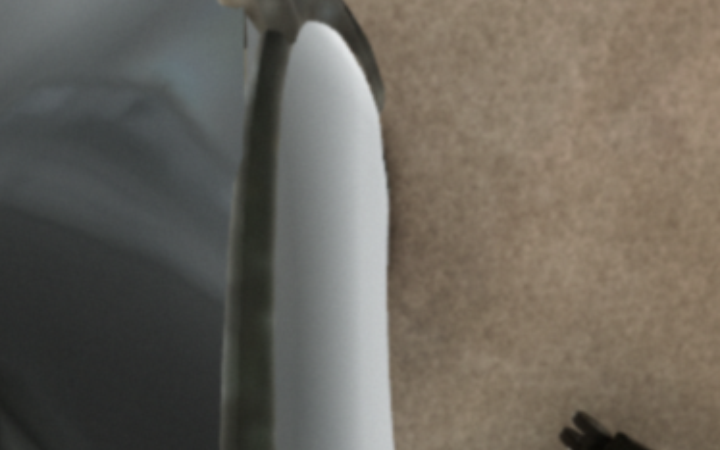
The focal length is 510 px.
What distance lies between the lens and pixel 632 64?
579 millimetres

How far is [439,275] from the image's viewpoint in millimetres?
620

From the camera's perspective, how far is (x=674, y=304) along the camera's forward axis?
618 millimetres

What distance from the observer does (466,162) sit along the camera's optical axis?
23.61 inches

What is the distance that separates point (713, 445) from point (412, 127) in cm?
57.1

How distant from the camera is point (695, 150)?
591 millimetres

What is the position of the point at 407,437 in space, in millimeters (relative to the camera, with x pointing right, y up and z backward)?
(63, -282, -653)

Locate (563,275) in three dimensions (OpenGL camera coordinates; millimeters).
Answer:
(250, -64, -616)

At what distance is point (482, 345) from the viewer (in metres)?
0.631

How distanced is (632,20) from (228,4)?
0.628 m

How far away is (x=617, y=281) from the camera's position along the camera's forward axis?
0.615 m

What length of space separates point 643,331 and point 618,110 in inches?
10.77

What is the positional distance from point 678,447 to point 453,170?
0.474m

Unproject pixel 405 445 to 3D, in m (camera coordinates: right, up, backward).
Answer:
(0.061, -0.293, -0.654)

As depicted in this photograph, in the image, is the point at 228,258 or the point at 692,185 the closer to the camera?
the point at 228,258

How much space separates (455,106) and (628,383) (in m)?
0.414

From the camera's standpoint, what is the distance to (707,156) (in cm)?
59.1

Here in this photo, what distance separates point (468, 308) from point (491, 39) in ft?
1.033

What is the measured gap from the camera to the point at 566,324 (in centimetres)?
62.5
